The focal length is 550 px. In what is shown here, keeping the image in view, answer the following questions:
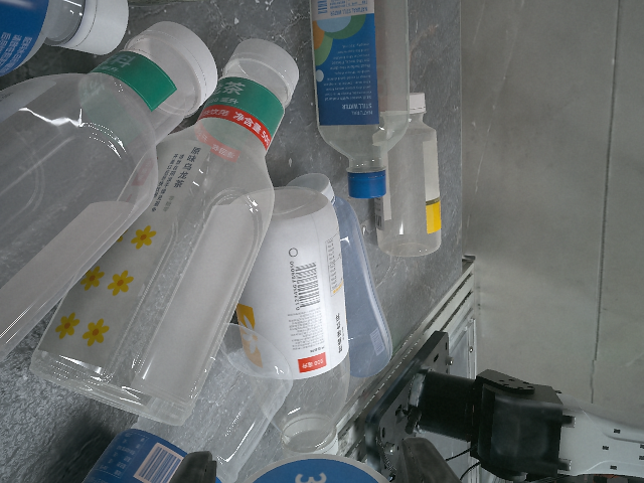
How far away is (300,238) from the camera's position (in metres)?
0.30

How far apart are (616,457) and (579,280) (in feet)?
1.15

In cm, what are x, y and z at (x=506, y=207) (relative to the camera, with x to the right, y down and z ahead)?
(27.2, -5.0, 81.4)

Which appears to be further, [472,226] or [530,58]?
[472,226]

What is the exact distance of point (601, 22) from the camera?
0.69m

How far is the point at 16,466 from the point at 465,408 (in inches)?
16.48

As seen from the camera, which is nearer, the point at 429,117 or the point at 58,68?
the point at 58,68

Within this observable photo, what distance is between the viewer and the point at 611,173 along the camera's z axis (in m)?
0.73

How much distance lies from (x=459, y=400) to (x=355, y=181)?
264mm

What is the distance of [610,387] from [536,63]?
1.581ft

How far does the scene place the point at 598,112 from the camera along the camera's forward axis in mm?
720

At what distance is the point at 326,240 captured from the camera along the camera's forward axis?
313 mm

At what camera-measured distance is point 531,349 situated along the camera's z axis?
86.0 cm

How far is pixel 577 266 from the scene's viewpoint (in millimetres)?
788

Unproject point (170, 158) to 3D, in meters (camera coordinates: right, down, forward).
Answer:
(-0.071, -0.039, 0.260)

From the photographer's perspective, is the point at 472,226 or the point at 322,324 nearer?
the point at 322,324

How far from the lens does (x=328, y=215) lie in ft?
1.03
